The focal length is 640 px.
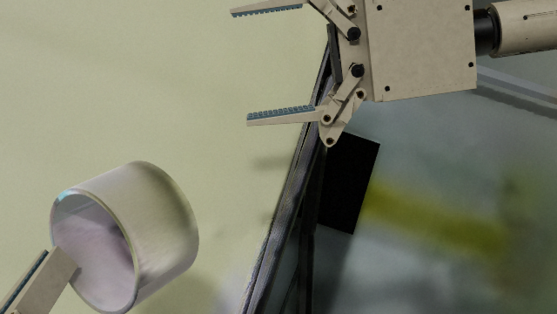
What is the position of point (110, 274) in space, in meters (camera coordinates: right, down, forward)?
(-0.116, 0.081, 0.441)

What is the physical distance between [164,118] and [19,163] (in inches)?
7.20

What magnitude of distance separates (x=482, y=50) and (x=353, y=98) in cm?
10.6

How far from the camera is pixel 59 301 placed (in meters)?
0.696

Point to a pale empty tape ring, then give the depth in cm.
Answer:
(128, 240), 37.2 cm

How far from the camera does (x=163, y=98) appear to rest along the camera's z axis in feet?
2.768

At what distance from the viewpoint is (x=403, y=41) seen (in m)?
0.486

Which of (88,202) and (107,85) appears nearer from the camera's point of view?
(88,202)

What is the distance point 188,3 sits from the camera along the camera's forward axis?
0.931 m

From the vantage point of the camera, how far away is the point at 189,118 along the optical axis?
0.833 meters

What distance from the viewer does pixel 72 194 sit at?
15.46 inches

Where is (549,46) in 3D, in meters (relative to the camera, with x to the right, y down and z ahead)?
(0.211, -0.086, 0.500)

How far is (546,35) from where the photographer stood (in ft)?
1.608

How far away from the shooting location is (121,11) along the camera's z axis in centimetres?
90.7

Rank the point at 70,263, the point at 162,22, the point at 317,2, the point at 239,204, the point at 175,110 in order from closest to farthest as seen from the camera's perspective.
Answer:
the point at 70,263
the point at 317,2
the point at 239,204
the point at 175,110
the point at 162,22

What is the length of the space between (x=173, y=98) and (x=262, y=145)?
13.5 cm

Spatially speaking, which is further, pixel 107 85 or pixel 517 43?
pixel 107 85

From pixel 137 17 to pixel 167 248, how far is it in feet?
1.928
